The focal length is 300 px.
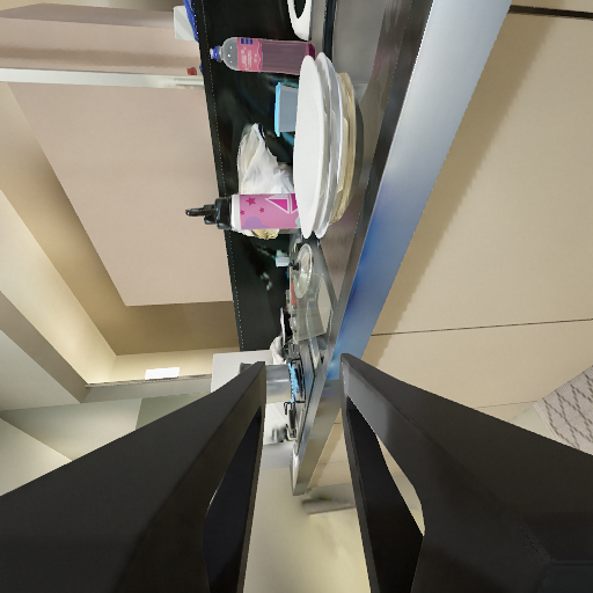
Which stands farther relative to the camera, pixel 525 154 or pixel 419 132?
pixel 525 154

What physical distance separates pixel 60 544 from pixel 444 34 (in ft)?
1.101

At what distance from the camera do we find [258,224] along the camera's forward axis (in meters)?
0.601

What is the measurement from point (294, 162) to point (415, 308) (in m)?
0.353

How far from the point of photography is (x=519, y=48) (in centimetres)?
27.4

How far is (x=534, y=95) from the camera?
306mm

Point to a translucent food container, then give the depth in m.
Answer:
[305,323], 0.641 m

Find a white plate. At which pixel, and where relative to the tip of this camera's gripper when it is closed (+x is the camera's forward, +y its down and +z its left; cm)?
(313, 175), offset (41.9, -23.6, -2.7)

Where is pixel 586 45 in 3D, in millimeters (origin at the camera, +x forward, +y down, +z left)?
(280, -233, -270)

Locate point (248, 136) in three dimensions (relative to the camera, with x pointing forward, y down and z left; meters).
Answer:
(0.849, -0.452, 0.135)

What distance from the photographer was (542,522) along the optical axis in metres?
0.024

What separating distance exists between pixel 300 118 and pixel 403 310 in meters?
0.377

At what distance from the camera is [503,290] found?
54.1 centimetres

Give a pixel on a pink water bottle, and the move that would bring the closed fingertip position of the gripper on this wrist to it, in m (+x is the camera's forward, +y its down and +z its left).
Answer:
(275,211), offset (0.488, -0.193, 0.044)

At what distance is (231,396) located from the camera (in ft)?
0.206

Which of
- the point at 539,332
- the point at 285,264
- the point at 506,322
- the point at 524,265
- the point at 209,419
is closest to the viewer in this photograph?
the point at 209,419

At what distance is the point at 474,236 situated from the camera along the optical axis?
437 mm

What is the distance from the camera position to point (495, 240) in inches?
17.64

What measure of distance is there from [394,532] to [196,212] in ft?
1.916
